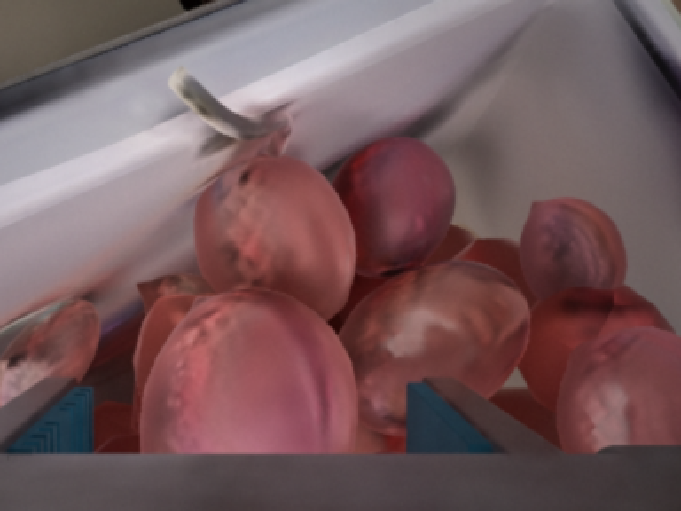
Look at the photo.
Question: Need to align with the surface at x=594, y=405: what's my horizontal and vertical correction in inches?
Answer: 2.6 in right; 0.1 in up

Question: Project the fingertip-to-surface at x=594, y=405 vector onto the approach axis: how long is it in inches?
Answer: 0.5 in

